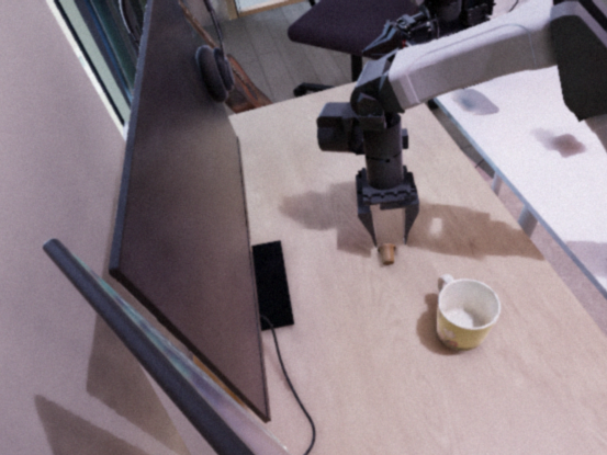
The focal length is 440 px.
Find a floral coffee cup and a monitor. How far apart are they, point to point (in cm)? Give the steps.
Floral coffee cup: at (461, 329), depth ≈ 59.2 cm
Monitor: at (217, 441), depth ≈ 13.5 cm
Difference across the image ≈ 23.2 cm
Depth difference = 59.2 - 13.5 = 45.7 cm
Total distance = √(difference across the image² + depth difference²) = √(23.2² + 45.7²) = 51.3 cm
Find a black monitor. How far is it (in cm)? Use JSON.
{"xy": [165, 173], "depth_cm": 38.7}
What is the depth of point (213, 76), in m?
0.64
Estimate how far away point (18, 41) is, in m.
0.45
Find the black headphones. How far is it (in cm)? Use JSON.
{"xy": [215, 72], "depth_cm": 64.2}
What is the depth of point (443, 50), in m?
0.51
